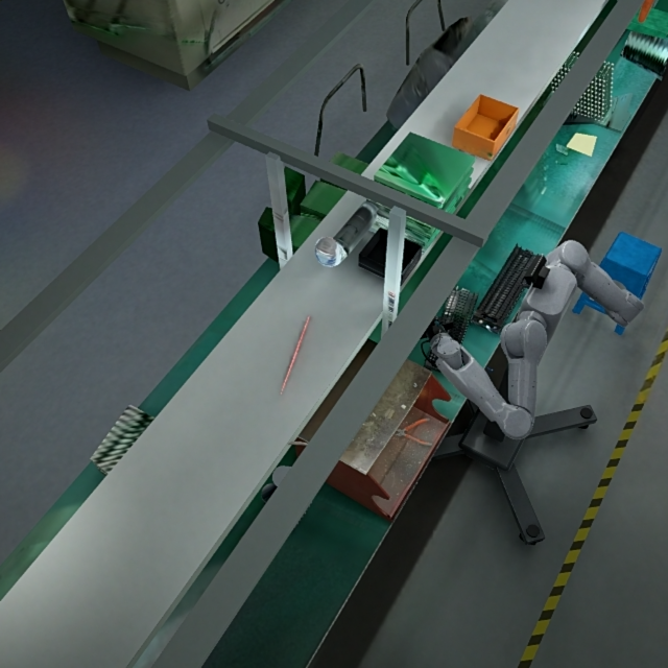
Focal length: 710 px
Q1. Is the blue plastic stool at (x=628, y=251) more distant from the camera than 200 centimeters? Format: JSON
A1. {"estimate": true}

Q2. Distance from the orange storage box at (x=484, y=143) to pixel (x=201, y=518) in cm? Format: JSON
A2. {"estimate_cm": 180}

Q3. Do you think pixel (x=516, y=15) or the black rack at (x=499, y=309) is closer to the camera? Format: JSON
A3. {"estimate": "black rack at (x=499, y=309)"}

Q4. How far off is the orange storage box at (x=484, y=143) from whoever took this picture in cm? Format: JSON
A4. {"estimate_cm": 282}

Q5. When you look at this picture and think about how far things are from the camera, which would you say is nearer, pixel (x=40, y=611) or pixel (x=189, y=665)? Format: JSON
A5. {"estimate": "pixel (x=189, y=665)"}

Q6. For this image, determine the depth of pixel (x=514, y=29). In cm, please. Format: JSON
A6. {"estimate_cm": 337}

Q7. Please identify which of pixel (x=280, y=491) and pixel (x=105, y=647) is nearest the camera. Format: JSON
A7. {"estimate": "pixel (x=280, y=491)"}

